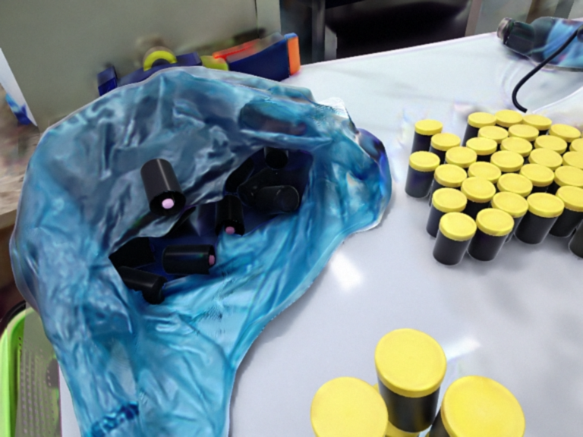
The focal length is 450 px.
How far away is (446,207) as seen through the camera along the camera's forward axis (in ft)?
1.413

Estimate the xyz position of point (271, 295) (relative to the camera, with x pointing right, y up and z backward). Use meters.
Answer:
(-0.017, -0.067, -0.390)

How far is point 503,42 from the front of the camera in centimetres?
80.0

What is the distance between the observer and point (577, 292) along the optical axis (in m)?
0.416

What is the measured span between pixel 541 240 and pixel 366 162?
0.630ft

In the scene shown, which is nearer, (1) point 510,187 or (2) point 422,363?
(2) point 422,363

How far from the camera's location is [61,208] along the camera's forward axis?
1.257ft

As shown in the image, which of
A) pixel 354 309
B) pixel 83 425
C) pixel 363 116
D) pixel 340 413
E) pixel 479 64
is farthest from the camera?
pixel 479 64

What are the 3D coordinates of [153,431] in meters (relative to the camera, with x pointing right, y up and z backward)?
(-0.099, -0.153, -0.324)

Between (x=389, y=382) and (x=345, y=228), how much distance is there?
0.280 meters

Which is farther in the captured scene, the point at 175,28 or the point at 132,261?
the point at 175,28

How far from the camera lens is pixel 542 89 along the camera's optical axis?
2.327 feet

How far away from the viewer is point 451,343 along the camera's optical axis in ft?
1.250

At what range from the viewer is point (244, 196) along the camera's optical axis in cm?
50.3

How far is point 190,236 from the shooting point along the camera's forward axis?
0.484 metres

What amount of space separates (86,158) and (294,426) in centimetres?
30.8

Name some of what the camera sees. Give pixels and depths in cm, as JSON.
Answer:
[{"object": "capped tube", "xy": [417, 381], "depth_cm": 19.7}]

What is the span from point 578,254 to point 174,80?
0.447 metres
